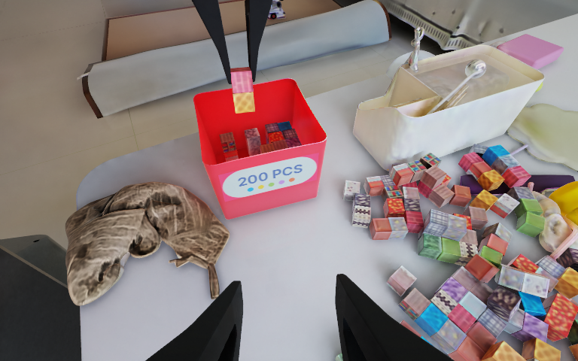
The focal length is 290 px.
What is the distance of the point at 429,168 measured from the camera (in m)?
0.387

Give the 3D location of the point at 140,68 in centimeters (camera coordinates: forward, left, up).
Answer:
(149.9, 77.3, 58.1)

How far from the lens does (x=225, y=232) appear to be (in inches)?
14.60

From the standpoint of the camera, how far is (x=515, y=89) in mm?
398

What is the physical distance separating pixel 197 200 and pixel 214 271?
0.108 metres

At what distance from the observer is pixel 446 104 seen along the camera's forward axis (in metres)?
0.379

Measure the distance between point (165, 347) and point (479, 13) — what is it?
196.7 centimetres

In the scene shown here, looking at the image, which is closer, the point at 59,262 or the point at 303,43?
the point at 59,262

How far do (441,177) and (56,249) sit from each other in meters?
0.737

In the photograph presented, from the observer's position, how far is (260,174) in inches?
13.06

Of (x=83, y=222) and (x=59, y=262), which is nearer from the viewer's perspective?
(x=83, y=222)

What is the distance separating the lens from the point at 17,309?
328 millimetres

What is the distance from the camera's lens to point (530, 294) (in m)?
0.299

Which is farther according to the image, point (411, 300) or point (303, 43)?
point (303, 43)

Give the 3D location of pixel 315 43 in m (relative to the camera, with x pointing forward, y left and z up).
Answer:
(1.719, -0.159, 0.819)

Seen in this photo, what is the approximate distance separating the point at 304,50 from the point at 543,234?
160.0 cm

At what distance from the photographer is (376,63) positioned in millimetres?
1727
